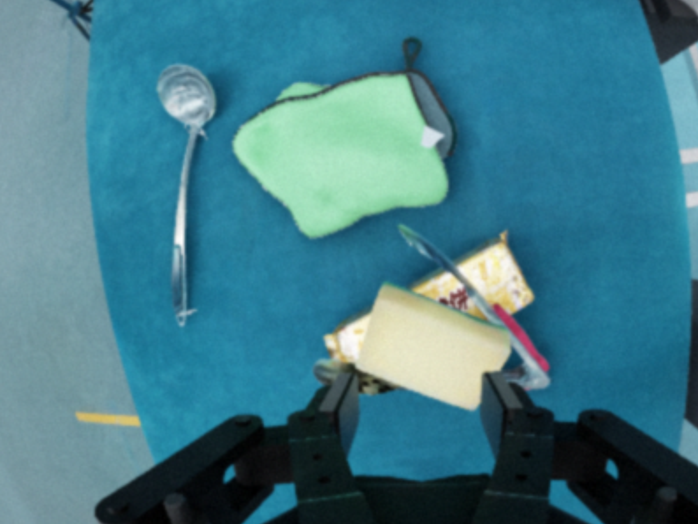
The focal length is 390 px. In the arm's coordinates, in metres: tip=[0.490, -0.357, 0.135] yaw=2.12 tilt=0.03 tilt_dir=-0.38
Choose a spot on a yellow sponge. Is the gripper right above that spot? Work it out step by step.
Yellow sponge: at (399, 352)
Going straight down, the gripper lands at: (422, 323)
Gap right in the image ~ -0.017 m
Gap up in the image ~ -0.025 m
Image right, in the arm's axes = (cos(yaw), sin(yaw)) = (cos(2.12), sin(2.12)) = (-0.522, 0.853)
Image up, in the arm's axes = (-sin(yaw), cos(yaw)) = (-0.853, -0.522)
Move = gap right * image right + gap up * image up = -0.017 * (-0.522, 0.853) + (-0.025) * (-0.853, -0.522) = (0.030, -0.001) m
New position = tip + move = (0.490, -0.357) + (0.030, -0.001) = (0.520, -0.358) m
Length of the move = sqrt(0.030**2 + (-0.001)**2) = 0.030 m
Lined up (within 0.02 m)? 0.030 >= 0.02, so no
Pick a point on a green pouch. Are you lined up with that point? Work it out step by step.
Green pouch: at (368, 116)
Going straight down, the gripper lands at: (422, 323)
Gap right in the image ~ -0.043 m
Gap up in the image ~ 0.161 m
Image right, in the arm's axes = (cos(yaw), sin(yaw)) = (cos(2.12), sin(2.12)) = (-0.522, 0.853)
Image up, in the arm's axes = (-sin(yaw), cos(yaw)) = (-0.853, -0.522)
Move = gap right * image right + gap up * image up = -0.043 * (-0.522, 0.853) + 0.161 * (-0.853, -0.522) = (-0.115, -0.121) m
New position = tip + move = (0.490, -0.357) + (-0.115, -0.121) = (0.375, -0.478) m
Length of the move = sqrt((-0.115)**2 + (-0.121)**2) = 0.167 m
Lined up (within 0.02 m)? 0.167 >= 0.02, so no
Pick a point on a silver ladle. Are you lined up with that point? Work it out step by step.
Silver ladle: at (187, 95)
Going straight down, the gripper lands at: (422, 323)
Gap right in the image ~ -0.238 m
Gap up in the image ~ 0.213 m
Image right, in the arm's axes = (cos(yaw), sin(yaw)) = (cos(2.12), sin(2.12)) = (-0.522, 0.853)
Image up, in the arm's axes = (-sin(yaw), cos(yaw)) = (-0.853, -0.522)
Move = gap right * image right + gap up * image up = -0.238 * (-0.522, 0.853) + 0.213 * (-0.853, -0.522) = (-0.057, -0.314) m
New position = tip + move = (0.490, -0.357) + (-0.057, -0.314) = (0.433, -0.671) m
Length of the move = sqrt((-0.057)**2 + (-0.314)**2) = 0.319 m
Lined up (within 0.02 m)? 0.319 >= 0.02, so no
